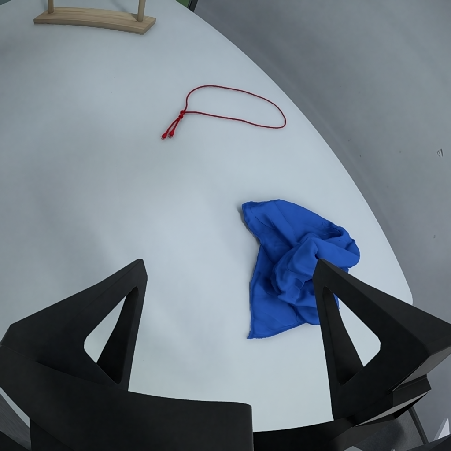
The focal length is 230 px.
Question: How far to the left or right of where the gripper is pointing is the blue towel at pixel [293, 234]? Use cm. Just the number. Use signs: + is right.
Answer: +9.9

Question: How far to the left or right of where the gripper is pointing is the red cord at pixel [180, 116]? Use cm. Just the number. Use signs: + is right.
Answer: -7.7

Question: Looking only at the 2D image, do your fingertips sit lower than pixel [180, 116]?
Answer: yes

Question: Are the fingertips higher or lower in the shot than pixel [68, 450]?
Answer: higher

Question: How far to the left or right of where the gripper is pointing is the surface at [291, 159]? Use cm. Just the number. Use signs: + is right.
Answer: +12.0

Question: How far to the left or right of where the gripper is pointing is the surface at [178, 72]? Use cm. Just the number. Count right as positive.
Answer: -9.9

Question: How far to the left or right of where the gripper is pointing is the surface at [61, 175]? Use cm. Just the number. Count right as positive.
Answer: -22.9

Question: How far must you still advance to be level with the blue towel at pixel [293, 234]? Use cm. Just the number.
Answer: 19.7

